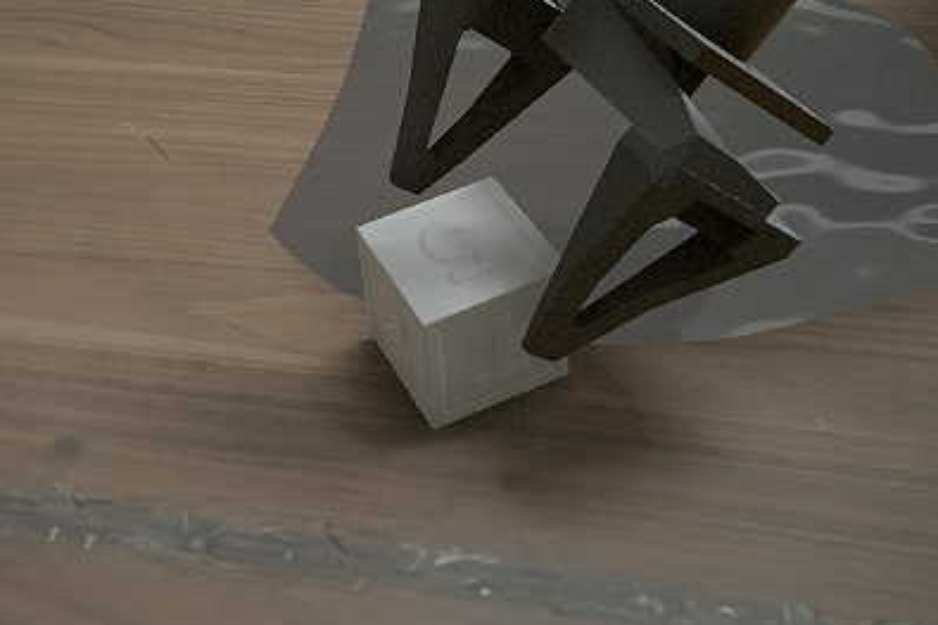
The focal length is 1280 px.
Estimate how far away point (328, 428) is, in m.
0.427
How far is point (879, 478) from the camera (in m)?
0.386
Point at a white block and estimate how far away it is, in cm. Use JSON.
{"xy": [419, 260], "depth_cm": 40.6}
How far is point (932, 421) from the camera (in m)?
0.400
